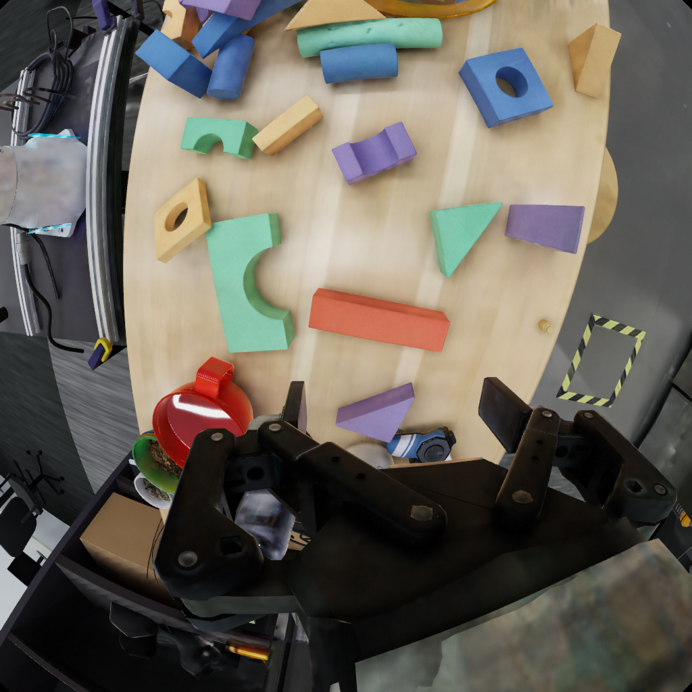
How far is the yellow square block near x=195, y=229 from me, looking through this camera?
306 mm
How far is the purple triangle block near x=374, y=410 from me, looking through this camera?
394 mm
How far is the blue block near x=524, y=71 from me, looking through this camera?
229 mm
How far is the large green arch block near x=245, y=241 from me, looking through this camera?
326 mm
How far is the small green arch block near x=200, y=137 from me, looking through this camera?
284 mm
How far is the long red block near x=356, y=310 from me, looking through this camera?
346 mm
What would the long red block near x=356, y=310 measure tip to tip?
149 mm
